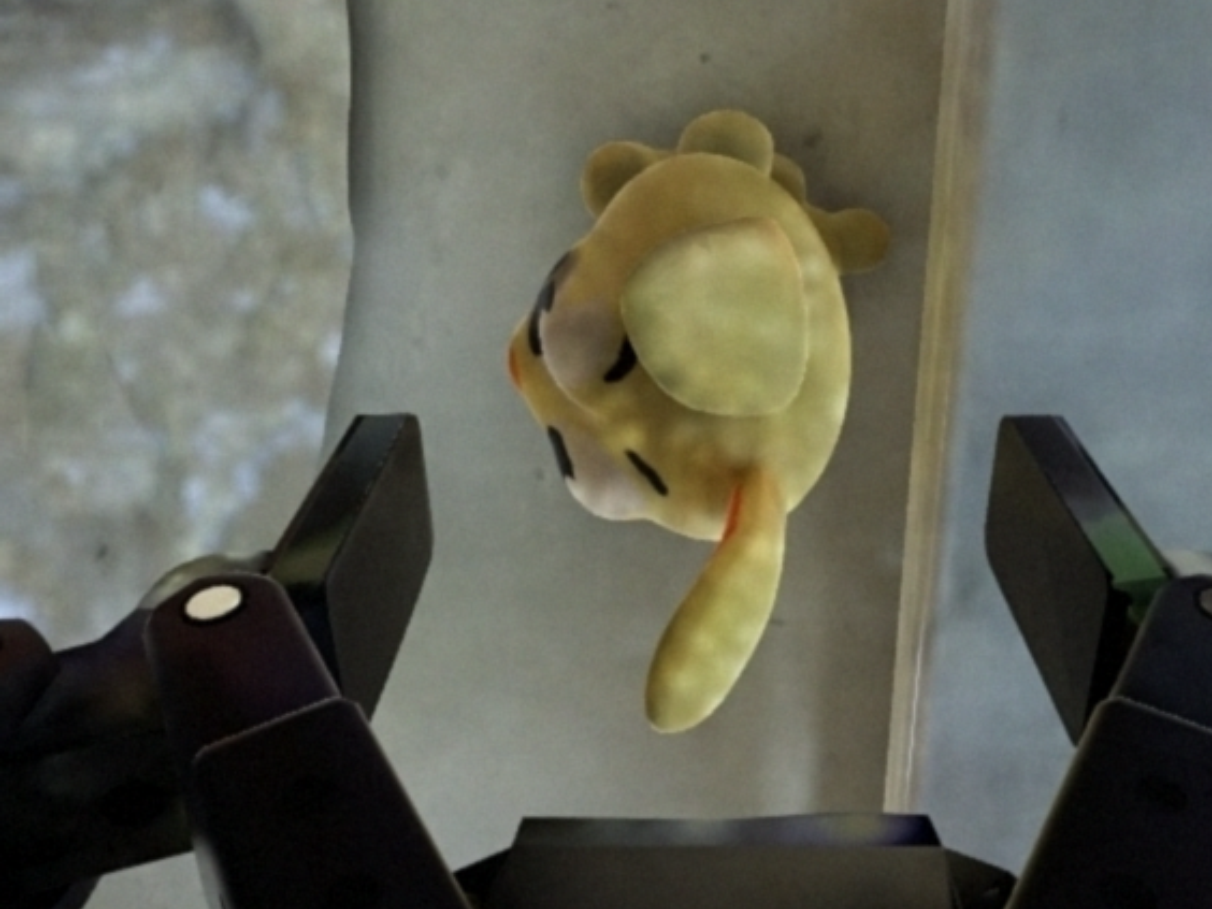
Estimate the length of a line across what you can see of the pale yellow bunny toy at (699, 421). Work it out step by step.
Real span: about 5.1 cm
Edge pixels: (509, 348), (822, 469)
Apparent span = sqrt((822 - 509)^2 + (469 - 348)^2) = 336 px
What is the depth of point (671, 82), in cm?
22.2
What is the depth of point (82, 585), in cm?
26.0
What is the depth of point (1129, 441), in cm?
17.3
